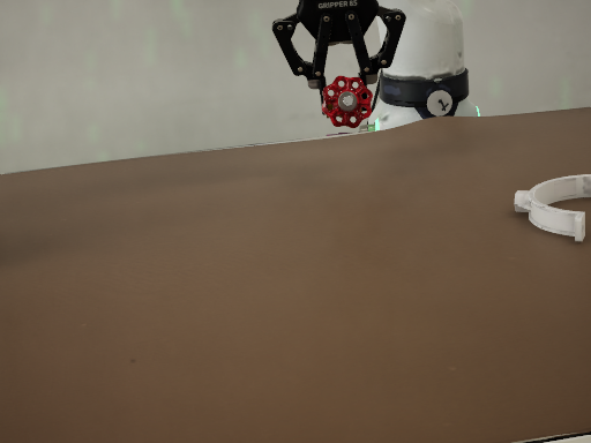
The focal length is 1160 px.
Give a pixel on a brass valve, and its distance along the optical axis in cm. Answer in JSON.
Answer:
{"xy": [348, 106], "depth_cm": 115.7}

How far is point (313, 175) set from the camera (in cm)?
124.0

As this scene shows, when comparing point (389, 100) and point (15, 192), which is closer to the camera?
point (15, 192)

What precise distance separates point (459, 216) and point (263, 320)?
0.267 metres

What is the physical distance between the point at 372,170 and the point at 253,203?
0.506ft

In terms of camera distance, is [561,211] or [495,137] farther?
[495,137]

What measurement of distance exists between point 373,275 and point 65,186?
1.596ft

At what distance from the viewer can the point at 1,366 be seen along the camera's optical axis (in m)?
0.823

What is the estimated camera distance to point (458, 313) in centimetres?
84.1

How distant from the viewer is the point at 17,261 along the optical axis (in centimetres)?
104.1

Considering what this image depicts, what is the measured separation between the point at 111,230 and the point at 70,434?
1.367 ft

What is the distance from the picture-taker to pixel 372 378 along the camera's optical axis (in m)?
0.751

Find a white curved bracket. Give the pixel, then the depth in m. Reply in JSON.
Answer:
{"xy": [567, 223], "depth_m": 0.973}

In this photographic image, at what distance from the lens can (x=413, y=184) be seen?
1.169m

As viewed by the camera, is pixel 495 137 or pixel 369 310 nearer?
pixel 369 310

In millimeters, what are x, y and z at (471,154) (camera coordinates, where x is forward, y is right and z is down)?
(1269, 193, -74)

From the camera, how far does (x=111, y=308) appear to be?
0.911 metres

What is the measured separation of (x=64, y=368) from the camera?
811 mm

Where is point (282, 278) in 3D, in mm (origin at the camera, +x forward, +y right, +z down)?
(943, -11, 47)
